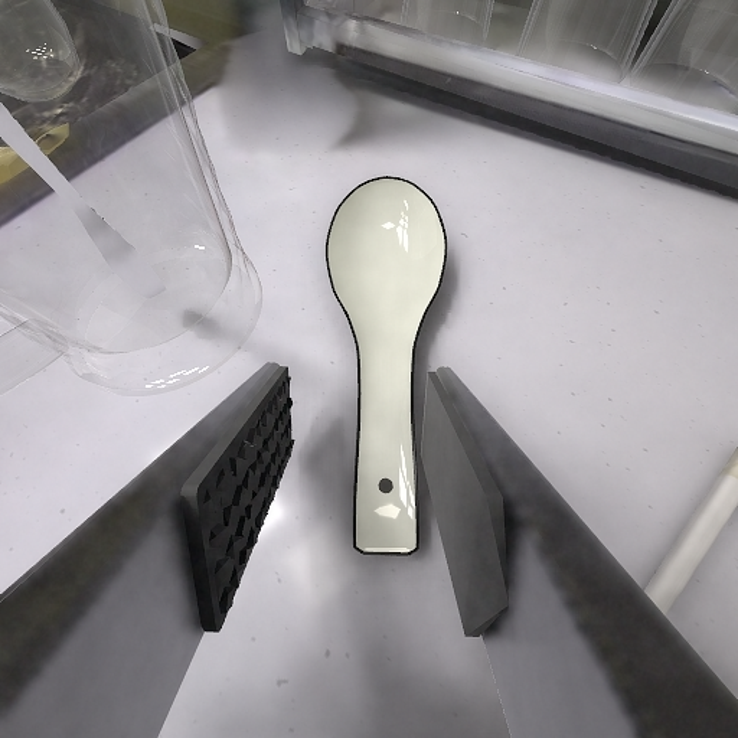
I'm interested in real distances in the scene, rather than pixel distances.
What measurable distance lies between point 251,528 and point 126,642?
0.098ft

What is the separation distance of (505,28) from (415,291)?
0.699 feet

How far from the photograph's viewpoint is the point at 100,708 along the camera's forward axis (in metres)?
0.030

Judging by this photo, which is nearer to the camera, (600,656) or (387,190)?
(600,656)

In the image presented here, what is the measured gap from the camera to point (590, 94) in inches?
6.33

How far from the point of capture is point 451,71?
0.573 ft

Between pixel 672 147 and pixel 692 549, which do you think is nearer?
pixel 692 549

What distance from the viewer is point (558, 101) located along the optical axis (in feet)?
0.533

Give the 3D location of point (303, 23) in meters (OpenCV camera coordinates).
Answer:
(-0.036, -0.190, 0.193)

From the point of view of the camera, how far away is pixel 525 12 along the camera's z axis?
0.748ft

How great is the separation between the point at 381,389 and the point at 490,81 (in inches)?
6.61

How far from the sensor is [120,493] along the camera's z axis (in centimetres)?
4.0

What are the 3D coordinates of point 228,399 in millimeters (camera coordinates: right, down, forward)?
(-26, 6, 66)

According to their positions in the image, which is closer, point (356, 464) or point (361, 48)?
point (356, 464)

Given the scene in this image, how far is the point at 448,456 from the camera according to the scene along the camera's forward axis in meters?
0.063

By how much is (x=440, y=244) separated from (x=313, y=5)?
7.37 inches

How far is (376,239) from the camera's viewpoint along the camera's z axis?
0.139 metres
